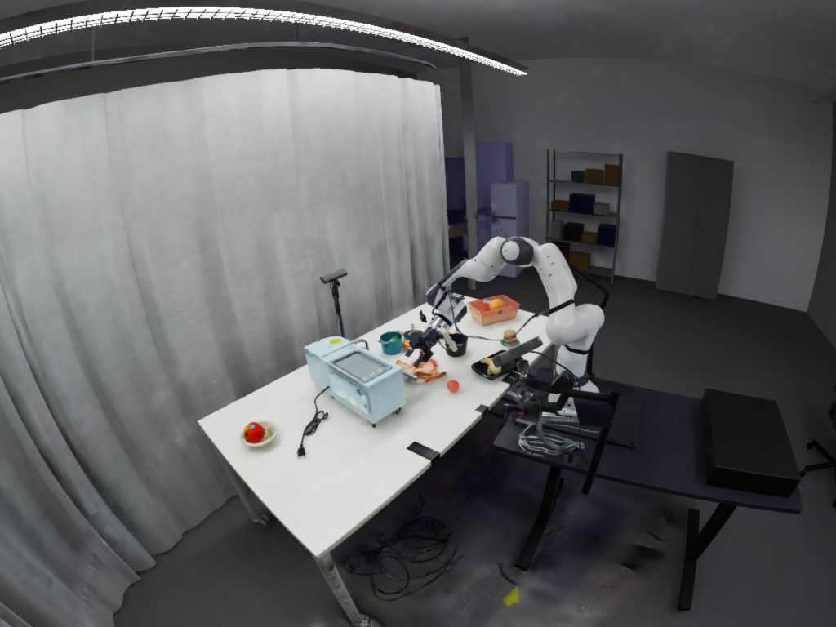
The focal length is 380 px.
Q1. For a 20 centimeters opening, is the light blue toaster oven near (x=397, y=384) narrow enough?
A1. no

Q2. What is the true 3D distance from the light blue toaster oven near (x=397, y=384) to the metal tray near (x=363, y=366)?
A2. 15 centimeters

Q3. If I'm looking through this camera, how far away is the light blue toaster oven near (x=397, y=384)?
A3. 143 centimeters

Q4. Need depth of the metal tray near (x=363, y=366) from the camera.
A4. 146 centimeters

